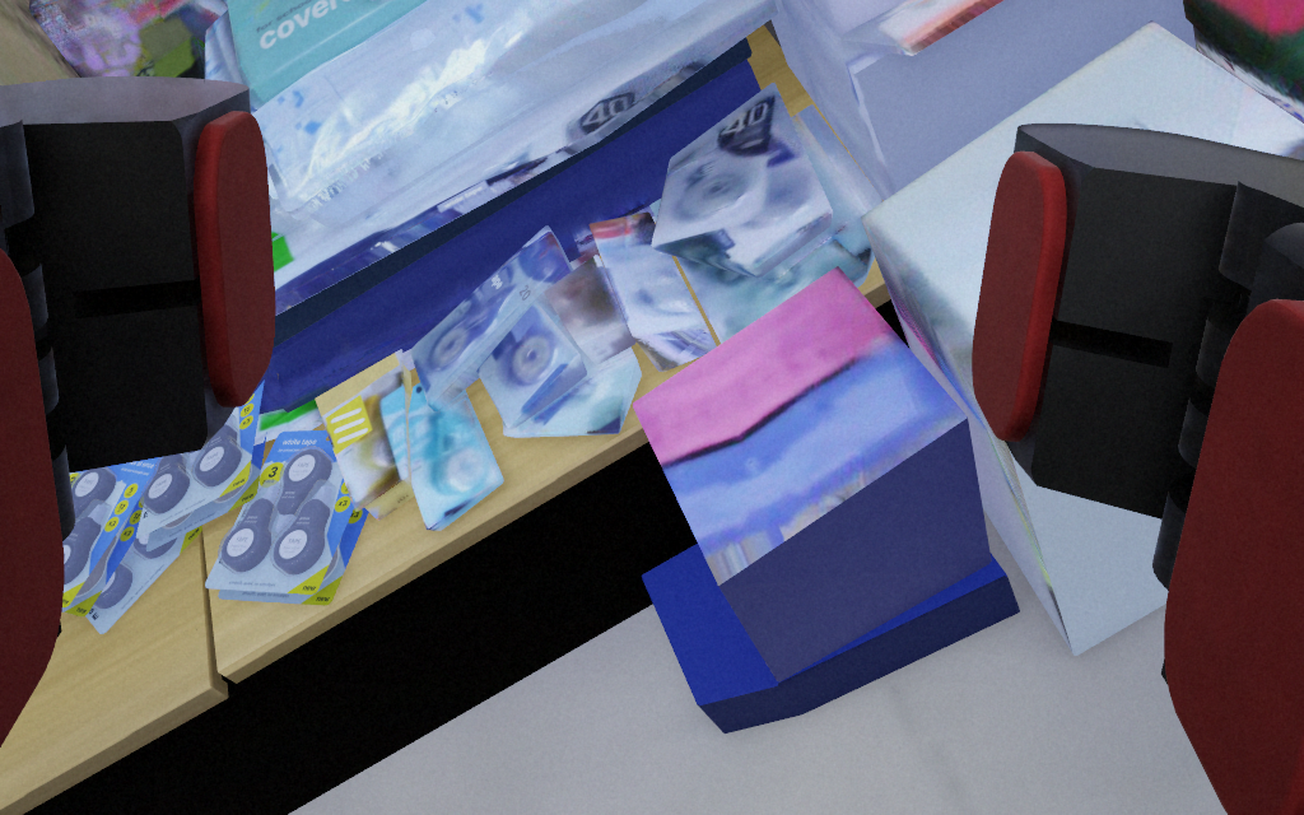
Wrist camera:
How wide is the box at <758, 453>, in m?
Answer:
0.196 metres
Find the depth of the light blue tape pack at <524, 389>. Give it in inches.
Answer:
38.0 inches
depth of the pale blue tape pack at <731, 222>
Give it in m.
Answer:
0.965 metres
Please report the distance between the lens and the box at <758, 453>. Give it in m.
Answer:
0.815 metres
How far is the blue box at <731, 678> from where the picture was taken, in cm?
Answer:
97.1 centimetres
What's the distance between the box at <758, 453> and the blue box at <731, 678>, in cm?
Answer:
24.8 centimetres
